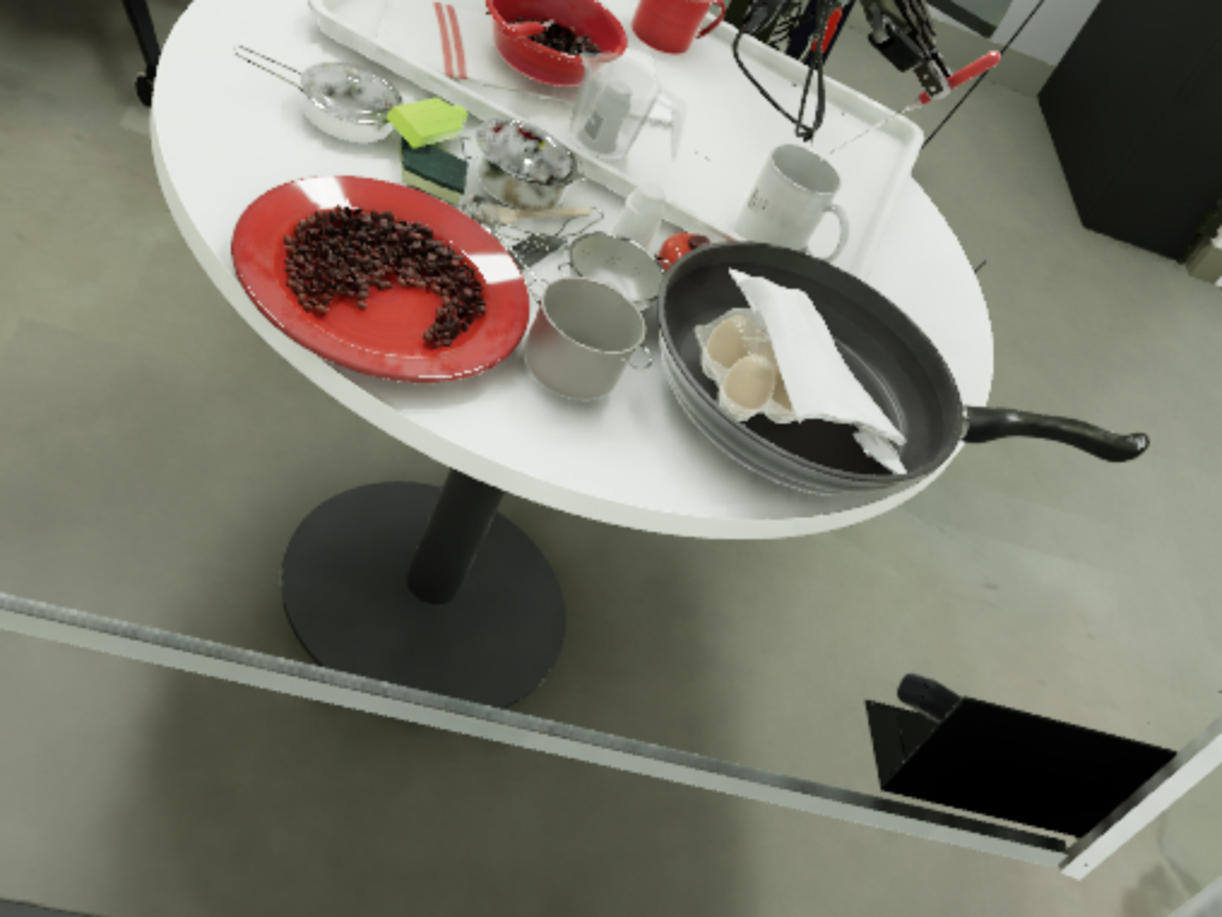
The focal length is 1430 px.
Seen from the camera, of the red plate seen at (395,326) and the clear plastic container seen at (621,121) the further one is the clear plastic container.
